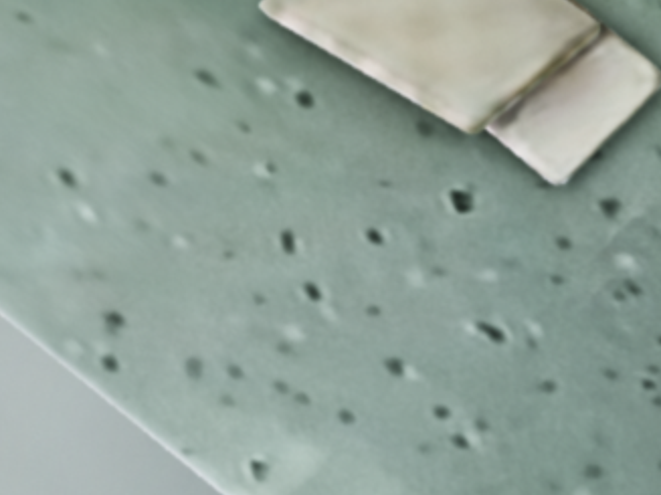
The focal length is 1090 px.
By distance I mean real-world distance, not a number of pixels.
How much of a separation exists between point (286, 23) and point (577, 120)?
0.488 ft

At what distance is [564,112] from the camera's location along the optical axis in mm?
514

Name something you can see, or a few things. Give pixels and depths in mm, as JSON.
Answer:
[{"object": "flat beige block", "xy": [482, 43], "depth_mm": 509}]

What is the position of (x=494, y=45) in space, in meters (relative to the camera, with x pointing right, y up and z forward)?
(0.077, 0.095, 0.508)

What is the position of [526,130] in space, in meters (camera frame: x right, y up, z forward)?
(0.094, 0.056, 0.518)

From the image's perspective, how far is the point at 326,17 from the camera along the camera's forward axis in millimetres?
525

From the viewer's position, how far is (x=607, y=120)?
51.0 cm

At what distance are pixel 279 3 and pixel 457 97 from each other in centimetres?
10.0

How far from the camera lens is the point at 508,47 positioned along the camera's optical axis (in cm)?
50.6

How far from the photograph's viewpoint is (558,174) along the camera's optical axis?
1.684 feet

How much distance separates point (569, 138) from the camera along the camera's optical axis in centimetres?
51.3

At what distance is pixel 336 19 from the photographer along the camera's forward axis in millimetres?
524

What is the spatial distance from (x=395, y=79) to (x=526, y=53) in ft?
0.207

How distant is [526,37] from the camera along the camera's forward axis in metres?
0.505

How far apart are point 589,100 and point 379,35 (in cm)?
10.5

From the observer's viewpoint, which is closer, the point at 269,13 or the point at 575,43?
the point at 575,43
